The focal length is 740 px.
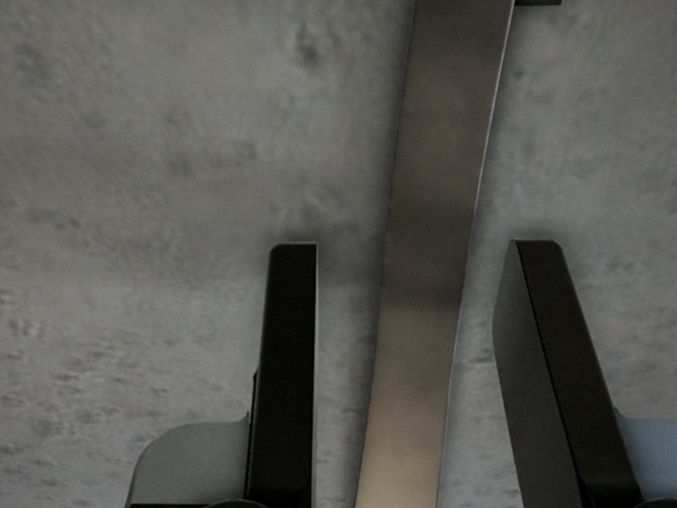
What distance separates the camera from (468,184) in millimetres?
96

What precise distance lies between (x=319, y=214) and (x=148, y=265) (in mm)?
29

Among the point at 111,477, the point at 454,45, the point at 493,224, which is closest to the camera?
the point at 454,45

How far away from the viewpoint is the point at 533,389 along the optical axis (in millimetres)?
90

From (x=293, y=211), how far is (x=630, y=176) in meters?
0.046

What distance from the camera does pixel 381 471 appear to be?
6.08 inches

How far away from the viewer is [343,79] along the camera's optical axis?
89mm

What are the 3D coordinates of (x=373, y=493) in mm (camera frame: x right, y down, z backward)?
(8, 52, -162)

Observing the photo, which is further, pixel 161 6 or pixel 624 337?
pixel 624 337

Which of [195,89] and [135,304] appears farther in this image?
[135,304]

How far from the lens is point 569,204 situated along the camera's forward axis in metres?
0.103

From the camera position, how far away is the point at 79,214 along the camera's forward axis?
4.18 inches

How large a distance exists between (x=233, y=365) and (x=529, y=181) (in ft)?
0.205

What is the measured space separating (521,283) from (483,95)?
25 mm

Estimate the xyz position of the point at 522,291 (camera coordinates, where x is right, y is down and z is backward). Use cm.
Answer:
(2.4, 0.5, -9.5)

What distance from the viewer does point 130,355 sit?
0.427 feet

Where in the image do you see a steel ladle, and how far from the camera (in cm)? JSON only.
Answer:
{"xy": [458, 124], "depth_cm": 8.9}

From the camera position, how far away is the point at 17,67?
89 millimetres
